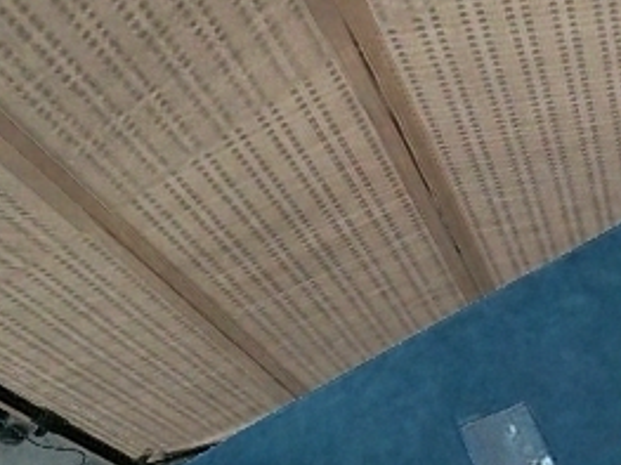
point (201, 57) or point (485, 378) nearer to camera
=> point (485, 378)
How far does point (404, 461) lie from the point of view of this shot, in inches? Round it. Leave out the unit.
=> 17
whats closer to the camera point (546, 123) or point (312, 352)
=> point (546, 123)
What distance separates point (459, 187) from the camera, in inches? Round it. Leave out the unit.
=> 34
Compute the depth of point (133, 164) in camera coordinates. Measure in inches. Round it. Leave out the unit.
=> 37
